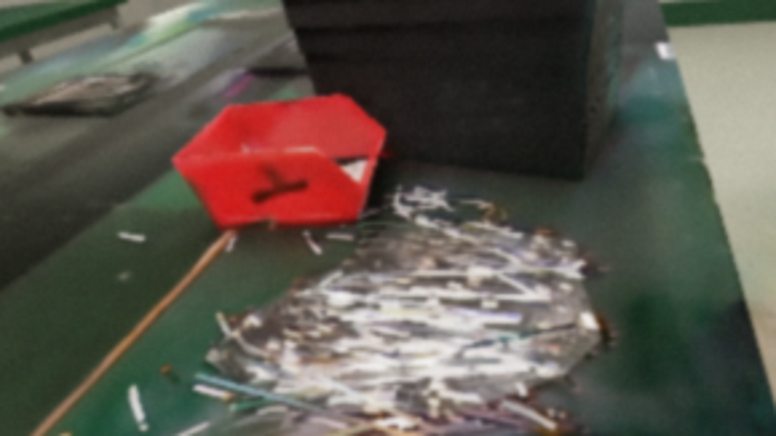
The red bin at x=236, y=175 width?
1: 25.6 centimeters 2: 62.2 centimeters 3: 39.9 centimeters 4: 16.4 centimeters
Answer: 4
